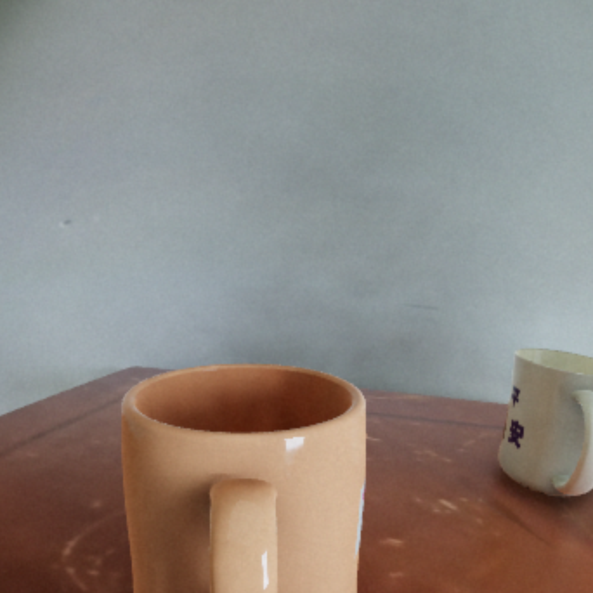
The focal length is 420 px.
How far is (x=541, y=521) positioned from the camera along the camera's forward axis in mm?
210

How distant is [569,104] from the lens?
1.369ft

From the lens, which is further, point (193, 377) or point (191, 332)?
point (191, 332)

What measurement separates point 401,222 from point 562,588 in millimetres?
408

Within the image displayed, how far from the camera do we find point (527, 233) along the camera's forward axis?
1.460ft

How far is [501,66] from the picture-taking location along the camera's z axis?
1.436 feet

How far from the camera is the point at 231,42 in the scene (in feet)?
1.738

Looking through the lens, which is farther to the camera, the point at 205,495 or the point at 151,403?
the point at 151,403

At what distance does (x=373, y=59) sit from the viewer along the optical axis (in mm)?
481

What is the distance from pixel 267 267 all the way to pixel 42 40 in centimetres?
67.1

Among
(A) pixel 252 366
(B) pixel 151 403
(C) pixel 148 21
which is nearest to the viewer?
(B) pixel 151 403

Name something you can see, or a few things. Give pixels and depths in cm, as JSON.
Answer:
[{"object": "peach mug", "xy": [292, 469], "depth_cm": 10.2}, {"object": "white mug", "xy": [555, 425], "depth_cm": 23.4}]

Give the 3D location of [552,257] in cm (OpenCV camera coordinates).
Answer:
(30.0, -6.0, 43.8)

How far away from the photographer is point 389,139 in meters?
0.484

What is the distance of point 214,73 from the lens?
0.540 m

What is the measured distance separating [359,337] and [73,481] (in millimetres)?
360

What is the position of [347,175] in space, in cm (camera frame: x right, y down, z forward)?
(6.3, -14.8, 50.1)
